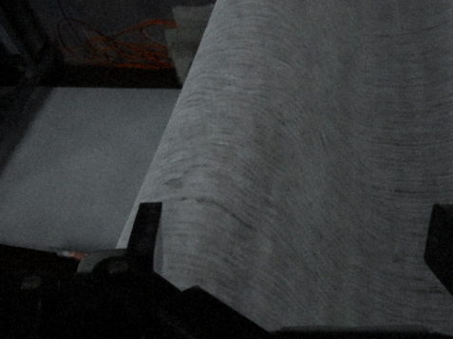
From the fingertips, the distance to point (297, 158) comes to 5.2 cm.
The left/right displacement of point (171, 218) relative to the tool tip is 4.1 cm to the left.
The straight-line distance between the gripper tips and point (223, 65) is 9.1 cm.
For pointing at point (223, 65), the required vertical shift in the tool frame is up.
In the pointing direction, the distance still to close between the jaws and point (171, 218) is 1.3 cm.
